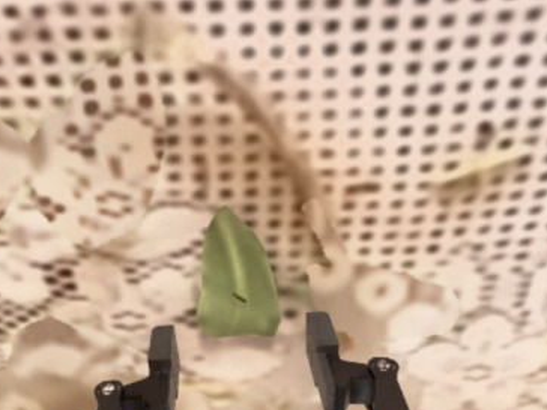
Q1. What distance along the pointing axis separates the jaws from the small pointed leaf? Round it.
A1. 2 centimeters.

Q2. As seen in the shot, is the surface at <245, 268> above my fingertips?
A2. Yes.

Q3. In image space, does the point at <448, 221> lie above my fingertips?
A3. Yes.

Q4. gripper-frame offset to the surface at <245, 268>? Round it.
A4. Right by 0 centimeters / up by 2 centimeters / forward by 2 centimeters.

